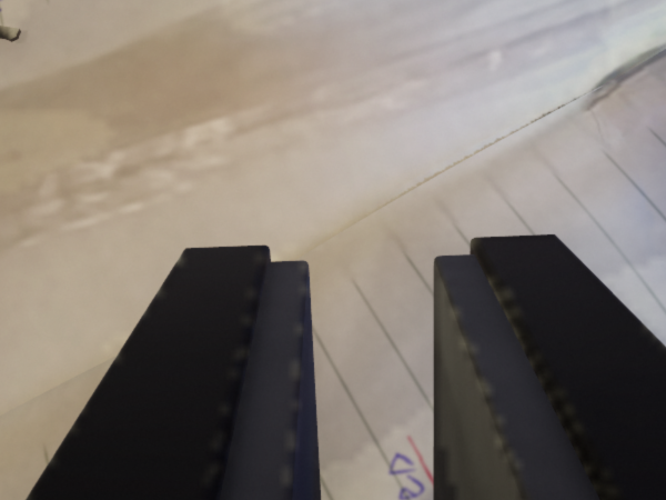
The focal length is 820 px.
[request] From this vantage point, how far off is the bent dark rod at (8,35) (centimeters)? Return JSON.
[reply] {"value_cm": 11.4}
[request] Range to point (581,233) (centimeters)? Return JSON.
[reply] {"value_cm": 9.8}
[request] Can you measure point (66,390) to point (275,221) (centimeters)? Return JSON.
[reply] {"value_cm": 3.5}
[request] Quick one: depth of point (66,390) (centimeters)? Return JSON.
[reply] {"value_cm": 10.5}
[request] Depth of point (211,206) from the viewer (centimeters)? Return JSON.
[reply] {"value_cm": 10.9}
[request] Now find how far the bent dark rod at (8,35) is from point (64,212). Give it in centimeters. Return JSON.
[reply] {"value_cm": 2.7}
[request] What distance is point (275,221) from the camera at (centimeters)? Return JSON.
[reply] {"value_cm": 10.9}
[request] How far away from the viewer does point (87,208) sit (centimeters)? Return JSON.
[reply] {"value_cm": 10.9}
